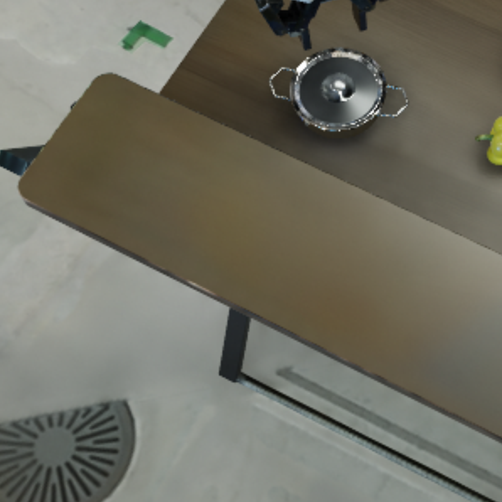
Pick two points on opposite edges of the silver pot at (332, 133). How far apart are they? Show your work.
Physical size ~ 9.8 cm
Opposite edges: (320, 51), (357, 134)
Size in pixels = sqrt((357 - 320)**2 + (134 - 51)**2) = 91 px
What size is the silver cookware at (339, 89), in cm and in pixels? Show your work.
Physical size ~ 9.0 cm
Opposite edges: (294, 89), (381, 89)
Size in pixels = 381 - 294 = 87 px
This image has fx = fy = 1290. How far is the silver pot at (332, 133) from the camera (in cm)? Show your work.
Depth = focal length * physical size / size in pixels = 1290 * 9.8 / 91 = 138.9 cm
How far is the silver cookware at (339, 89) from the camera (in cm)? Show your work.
Depth = focal length * physical size / size in pixels = 1290 * 9.0 / 87 = 133.4 cm
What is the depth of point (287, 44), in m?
1.39
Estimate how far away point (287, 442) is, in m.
1.90
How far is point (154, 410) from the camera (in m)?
1.93
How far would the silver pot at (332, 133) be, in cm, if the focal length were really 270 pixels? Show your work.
Depth = focal length * physical size / size in pixels = 270 * 9.8 / 91 = 29.1 cm
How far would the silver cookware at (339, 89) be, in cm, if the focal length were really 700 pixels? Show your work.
Depth = focal length * physical size / size in pixels = 700 * 9.0 / 87 = 72.4 cm
